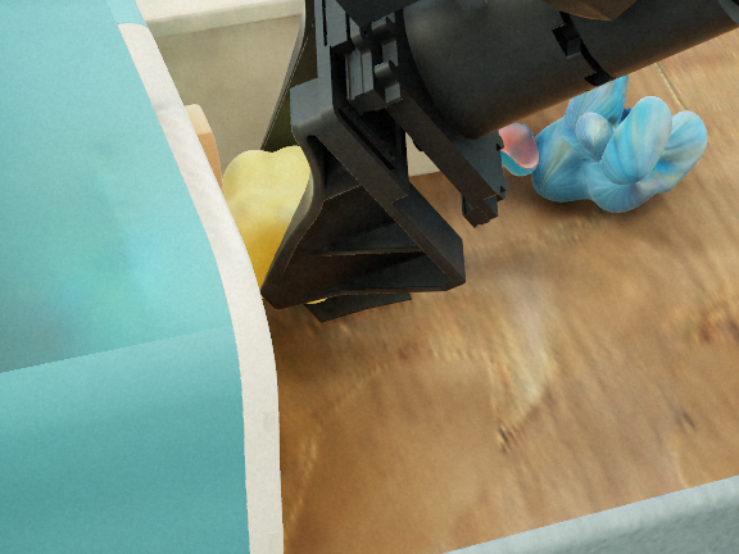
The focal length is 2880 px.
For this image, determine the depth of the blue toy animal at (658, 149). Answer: 1099 mm
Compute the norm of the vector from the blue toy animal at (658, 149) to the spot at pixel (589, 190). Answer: 35 mm
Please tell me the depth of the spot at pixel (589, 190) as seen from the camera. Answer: 1119 mm
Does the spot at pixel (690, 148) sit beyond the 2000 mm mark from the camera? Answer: no
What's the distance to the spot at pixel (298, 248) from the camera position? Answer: 1021 mm
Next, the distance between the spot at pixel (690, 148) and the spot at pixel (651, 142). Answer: 32 mm
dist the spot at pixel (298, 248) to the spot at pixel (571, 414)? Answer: 119 mm
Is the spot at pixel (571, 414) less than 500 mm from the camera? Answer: no
